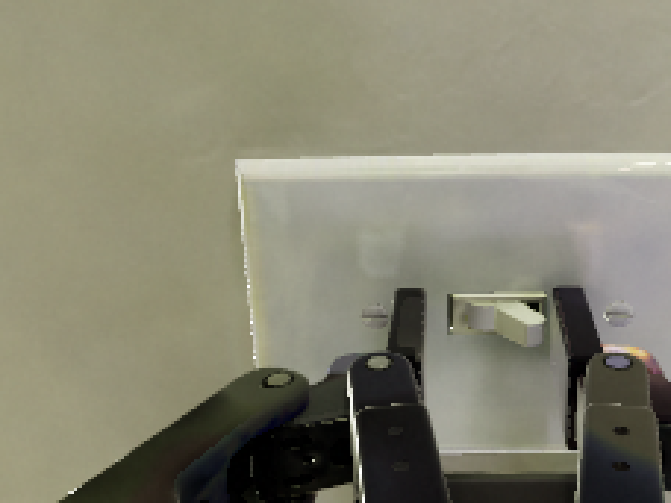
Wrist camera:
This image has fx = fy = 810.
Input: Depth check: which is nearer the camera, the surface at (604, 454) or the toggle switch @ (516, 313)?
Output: The surface at (604, 454)
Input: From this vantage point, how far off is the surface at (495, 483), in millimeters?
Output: 123 mm
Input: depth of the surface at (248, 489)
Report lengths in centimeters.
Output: 16.1 cm
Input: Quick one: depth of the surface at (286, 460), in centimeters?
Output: 15.1 cm
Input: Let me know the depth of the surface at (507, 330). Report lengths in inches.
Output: 7.7 in
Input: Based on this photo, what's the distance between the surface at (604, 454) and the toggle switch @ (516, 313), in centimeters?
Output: 7.9 cm
